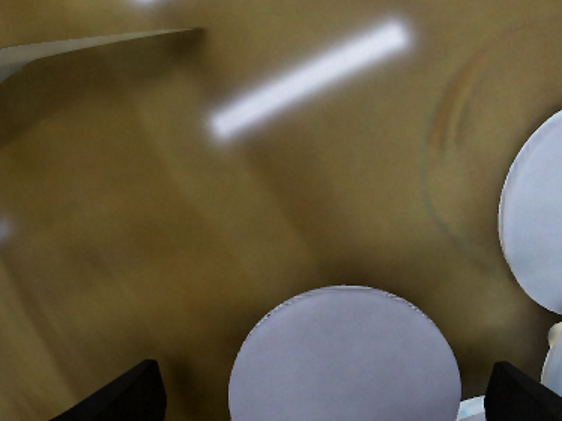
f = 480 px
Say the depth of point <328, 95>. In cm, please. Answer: Approx. 9.3 cm
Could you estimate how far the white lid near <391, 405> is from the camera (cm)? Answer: Approx. 10.3 cm
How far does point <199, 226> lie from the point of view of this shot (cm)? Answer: Approx. 10.4 cm
